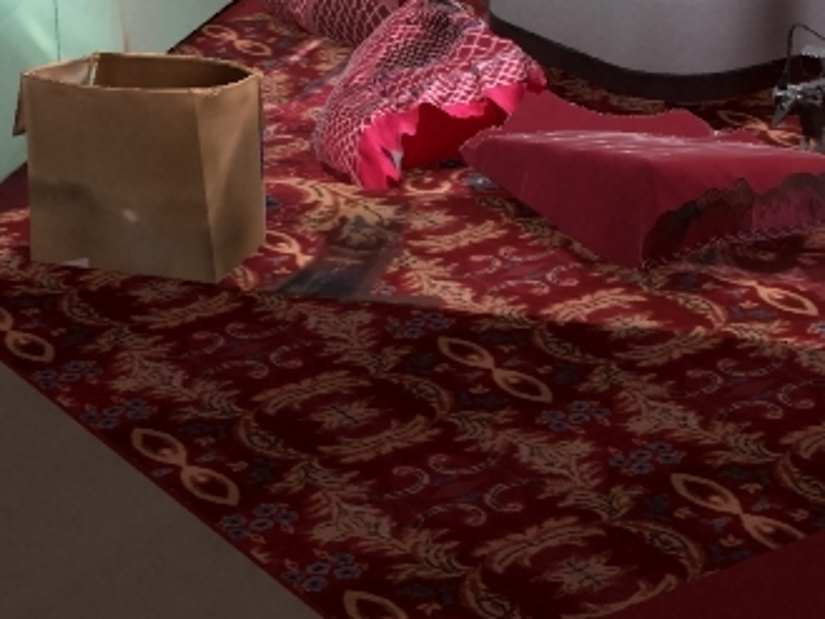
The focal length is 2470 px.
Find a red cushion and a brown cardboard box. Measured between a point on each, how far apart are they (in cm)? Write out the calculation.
Red cushion: at (648, 186), depth ≈ 326.7 cm
Brown cardboard box: at (131, 179), depth ≈ 331.8 cm
Gap across the image ≈ 69.2 cm
Depth gap = 331.8 - 326.7 = 5.1 cm
Distance = √(gap across the image² + depth gap²) = √(69.2² + 5.1²) = 69.4 cm
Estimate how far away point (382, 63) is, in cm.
389.9
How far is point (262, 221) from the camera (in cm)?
345.2
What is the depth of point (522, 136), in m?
3.59
